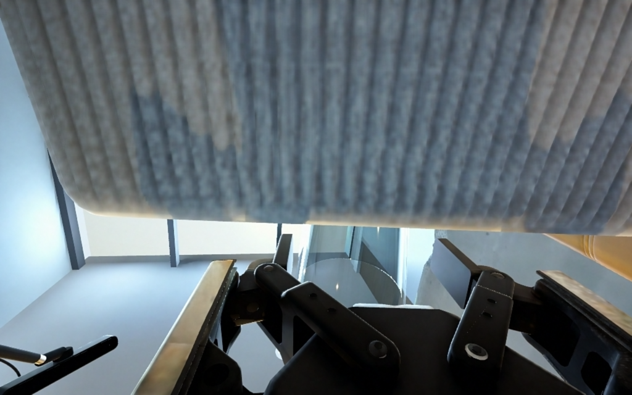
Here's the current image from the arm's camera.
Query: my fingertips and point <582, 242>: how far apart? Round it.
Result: I estimate 31 cm.
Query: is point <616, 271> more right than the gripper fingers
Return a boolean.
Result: True
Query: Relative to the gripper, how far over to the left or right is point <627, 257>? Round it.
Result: 28 cm to the right.
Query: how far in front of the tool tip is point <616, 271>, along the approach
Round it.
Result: About 8 cm.
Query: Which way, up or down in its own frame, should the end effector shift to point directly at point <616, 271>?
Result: It's down in the gripper's frame.
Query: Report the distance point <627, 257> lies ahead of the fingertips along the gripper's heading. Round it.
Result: Roughly 7 cm.
